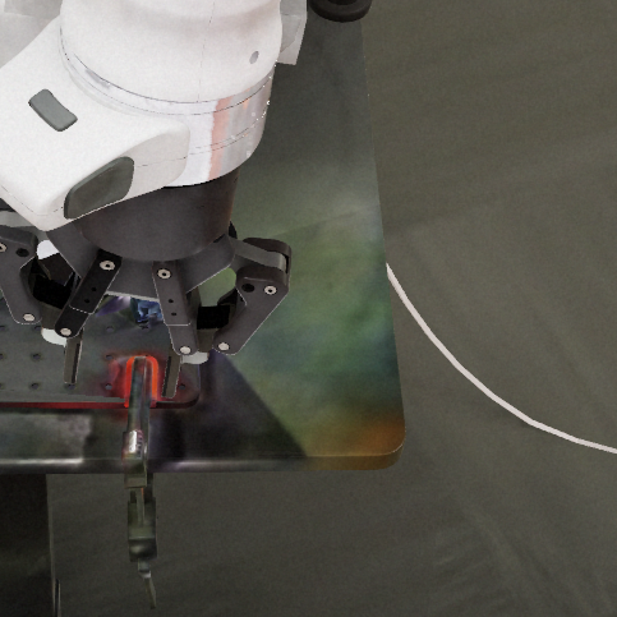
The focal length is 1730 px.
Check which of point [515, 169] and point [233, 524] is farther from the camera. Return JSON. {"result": "point [515, 169]"}
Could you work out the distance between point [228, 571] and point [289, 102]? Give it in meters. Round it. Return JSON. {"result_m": 0.7}
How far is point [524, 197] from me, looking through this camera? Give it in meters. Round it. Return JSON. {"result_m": 2.4}
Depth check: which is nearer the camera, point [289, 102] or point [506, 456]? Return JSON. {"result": "point [289, 102]"}
